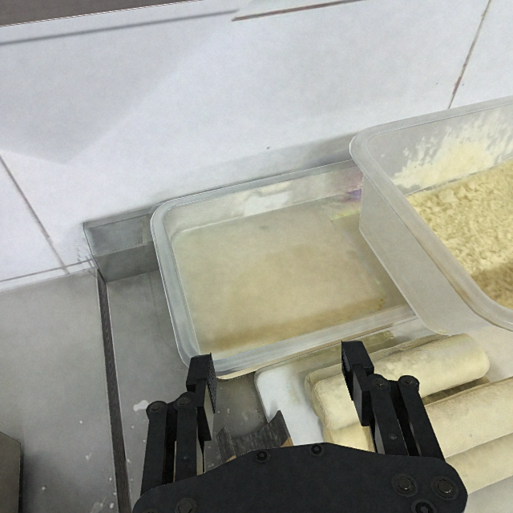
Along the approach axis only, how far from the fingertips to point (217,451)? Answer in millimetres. 176 millimetres along the approach axis.
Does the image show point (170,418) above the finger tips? No.
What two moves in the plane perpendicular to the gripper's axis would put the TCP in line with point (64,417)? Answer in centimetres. Move 22.7 centimetres left and 26.7 centimetres down.
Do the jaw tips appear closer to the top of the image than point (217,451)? Yes.
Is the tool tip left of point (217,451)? No.
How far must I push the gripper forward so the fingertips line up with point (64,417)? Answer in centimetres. 22.0 centimetres more.
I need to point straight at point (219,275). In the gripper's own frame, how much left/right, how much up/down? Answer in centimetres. You'd move 4.3 centimetres left and 13.1 centimetres down.
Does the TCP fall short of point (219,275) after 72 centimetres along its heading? No.
